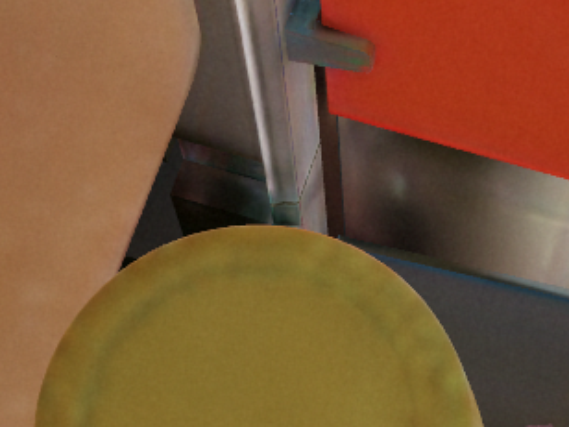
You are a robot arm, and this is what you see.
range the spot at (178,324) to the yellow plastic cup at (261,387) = 1.3 centimetres
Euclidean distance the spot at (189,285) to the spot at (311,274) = 1.5 centimetres
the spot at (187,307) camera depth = 18.5 centimetres
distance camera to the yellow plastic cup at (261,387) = 18.1 centimetres
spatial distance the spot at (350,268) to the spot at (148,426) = 3.1 centimetres
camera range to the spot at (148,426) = 17.9 centimetres
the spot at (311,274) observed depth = 18.6 centimetres
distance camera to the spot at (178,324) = 18.5 centimetres
